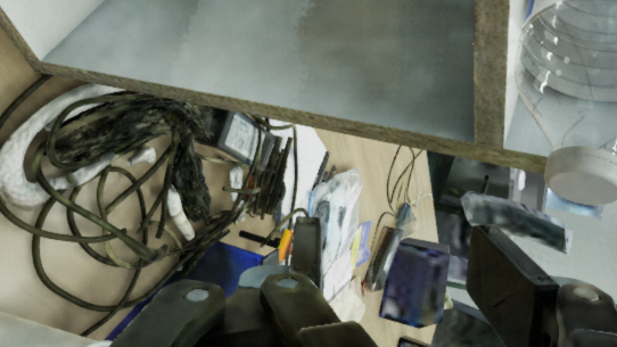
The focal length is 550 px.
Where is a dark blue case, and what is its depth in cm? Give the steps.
Pixel: (410, 284)
Edges: (409, 325), (424, 240)
Span in pixels = √((424 − 409)² + (325 − 240)²) = 86 px
Actual span ≈ 20.5 cm
Depth = focal length × actual span ÷ span in pixels = 550 × 20.5 ÷ 86 = 131.1 cm
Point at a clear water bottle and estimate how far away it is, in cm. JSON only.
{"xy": [590, 57], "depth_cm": 19.4}
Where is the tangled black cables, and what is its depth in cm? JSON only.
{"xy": [120, 130], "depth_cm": 44.7}
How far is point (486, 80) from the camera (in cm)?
21.9
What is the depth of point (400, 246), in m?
1.323
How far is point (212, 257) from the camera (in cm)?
57.6
